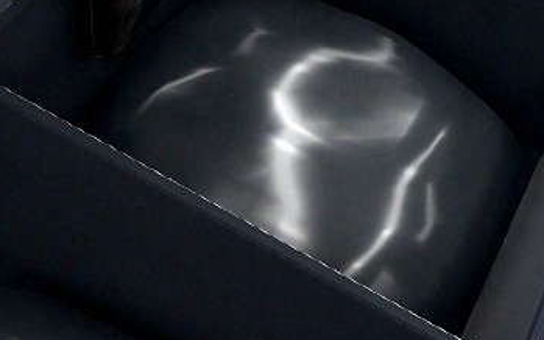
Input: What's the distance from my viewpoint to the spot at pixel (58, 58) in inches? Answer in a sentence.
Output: The distance from the camera to the spot at pixel (58, 58) is 9.1 inches.
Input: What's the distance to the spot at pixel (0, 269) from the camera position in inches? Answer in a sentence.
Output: In camera coordinates, the spot at pixel (0, 269) has a depth of 9.2 inches.
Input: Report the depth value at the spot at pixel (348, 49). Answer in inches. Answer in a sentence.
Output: Measured from the camera, the spot at pixel (348, 49) is 10.0 inches away.
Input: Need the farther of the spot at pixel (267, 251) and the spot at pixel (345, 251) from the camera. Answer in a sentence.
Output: For the spot at pixel (267, 251) versus the spot at pixel (345, 251), the deeper object is the spot at pixel (345, 251).
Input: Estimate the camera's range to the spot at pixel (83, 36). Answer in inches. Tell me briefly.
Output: The spot at pixel (83, 36) sits 9.3 inches from the camera.
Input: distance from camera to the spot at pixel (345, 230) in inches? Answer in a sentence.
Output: The camera sees the spot at pixel (345, 230) at a depth of 8.8 inches.
